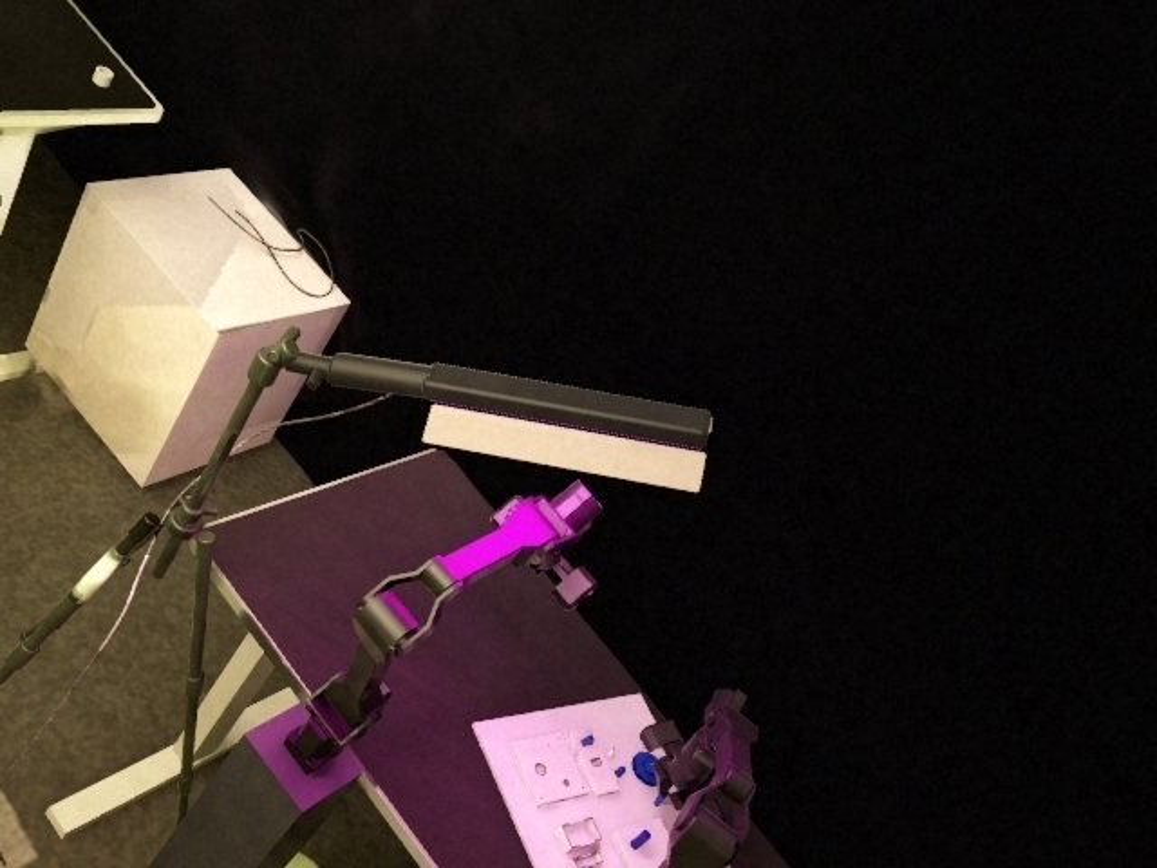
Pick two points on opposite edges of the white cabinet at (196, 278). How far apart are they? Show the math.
Actual size ≈ 68.0 cm
Edge pixels: (67, 396), (269, 212)
Size in pixels = √((269 - 67)² + (396 - 212)²) = 273 px
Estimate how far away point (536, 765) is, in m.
1.930
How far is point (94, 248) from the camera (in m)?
2.796
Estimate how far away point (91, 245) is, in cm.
279.9
